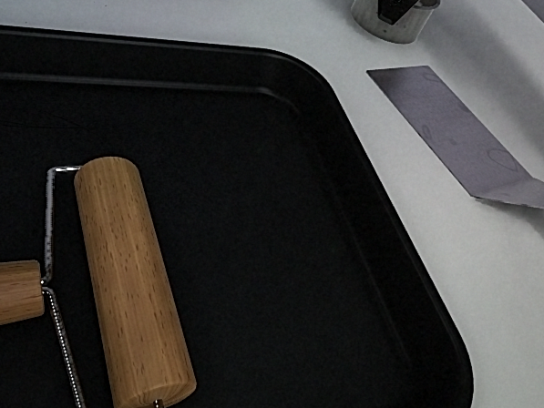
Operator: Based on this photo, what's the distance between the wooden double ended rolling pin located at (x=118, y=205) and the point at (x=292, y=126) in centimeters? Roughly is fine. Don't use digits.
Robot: Fifteen centimetres
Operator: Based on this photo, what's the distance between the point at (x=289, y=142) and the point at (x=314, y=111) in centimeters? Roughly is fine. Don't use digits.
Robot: Three centimetres
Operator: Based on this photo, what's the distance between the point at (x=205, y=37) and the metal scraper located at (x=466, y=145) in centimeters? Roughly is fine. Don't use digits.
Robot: Twenty centimetres
